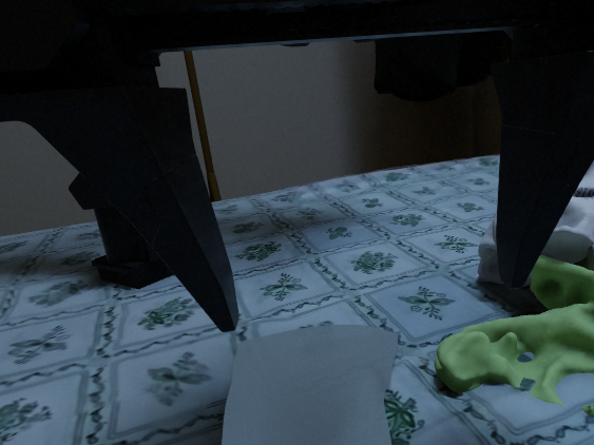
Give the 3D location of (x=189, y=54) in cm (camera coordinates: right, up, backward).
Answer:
(-25.3, 42.4, -132.4)

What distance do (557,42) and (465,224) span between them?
413mm

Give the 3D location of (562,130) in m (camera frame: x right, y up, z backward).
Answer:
(0.067, 0.023, -0.111)

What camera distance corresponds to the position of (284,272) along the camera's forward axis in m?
0.448

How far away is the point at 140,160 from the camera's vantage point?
0.114 m

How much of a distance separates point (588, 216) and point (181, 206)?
9.55 inches

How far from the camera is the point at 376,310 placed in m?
0.344

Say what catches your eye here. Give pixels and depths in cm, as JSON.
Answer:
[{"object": "light grey pouch", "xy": [291, 437], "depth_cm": 21.6}, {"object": "green cloth", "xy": [585, 311], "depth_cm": 24.8}]

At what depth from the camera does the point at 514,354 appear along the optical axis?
0.846ft

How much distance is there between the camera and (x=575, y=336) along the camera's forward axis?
0.243 meters

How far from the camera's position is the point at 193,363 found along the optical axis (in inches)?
12.54

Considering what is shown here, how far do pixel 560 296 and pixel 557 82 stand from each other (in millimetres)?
200

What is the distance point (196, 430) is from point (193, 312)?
0.478ft

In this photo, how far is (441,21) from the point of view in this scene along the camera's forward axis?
124 mm

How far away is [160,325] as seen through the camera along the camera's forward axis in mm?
378
